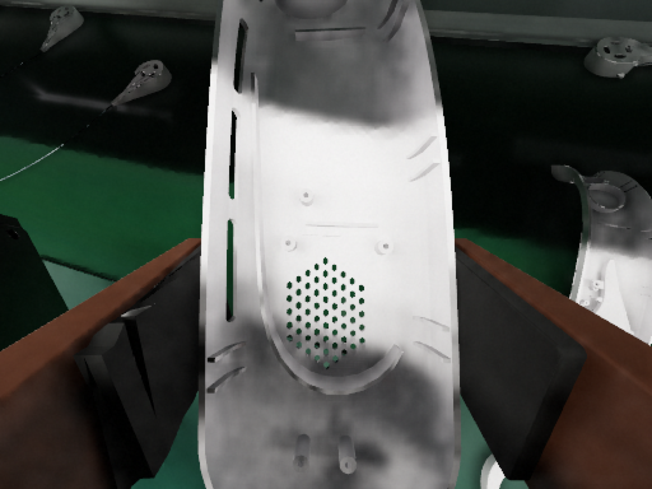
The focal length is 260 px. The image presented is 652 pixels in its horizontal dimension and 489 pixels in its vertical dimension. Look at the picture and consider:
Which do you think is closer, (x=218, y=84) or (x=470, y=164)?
(x=218, y=84)

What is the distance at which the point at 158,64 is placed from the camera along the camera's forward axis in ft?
1.220

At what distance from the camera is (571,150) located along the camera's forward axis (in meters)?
0.278

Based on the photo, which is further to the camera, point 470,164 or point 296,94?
point 470,164

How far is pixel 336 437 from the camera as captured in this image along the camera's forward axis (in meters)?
0.068

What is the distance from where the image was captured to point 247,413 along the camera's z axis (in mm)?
65

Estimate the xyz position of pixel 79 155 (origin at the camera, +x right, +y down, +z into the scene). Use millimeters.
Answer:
(-336, -121, 357)

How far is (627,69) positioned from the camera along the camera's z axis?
292mm

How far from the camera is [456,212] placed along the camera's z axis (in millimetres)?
271

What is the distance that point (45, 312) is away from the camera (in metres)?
0.109

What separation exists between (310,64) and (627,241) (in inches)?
11.20

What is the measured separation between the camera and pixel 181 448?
0.701ft

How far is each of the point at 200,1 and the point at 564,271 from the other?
61.6 cm

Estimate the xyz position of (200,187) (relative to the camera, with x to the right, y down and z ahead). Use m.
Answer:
(-0.152, -0.069, 0.317)

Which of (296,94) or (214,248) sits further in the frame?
(296,94)

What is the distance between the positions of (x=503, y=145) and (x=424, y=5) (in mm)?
258

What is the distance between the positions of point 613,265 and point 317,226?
26.7cm
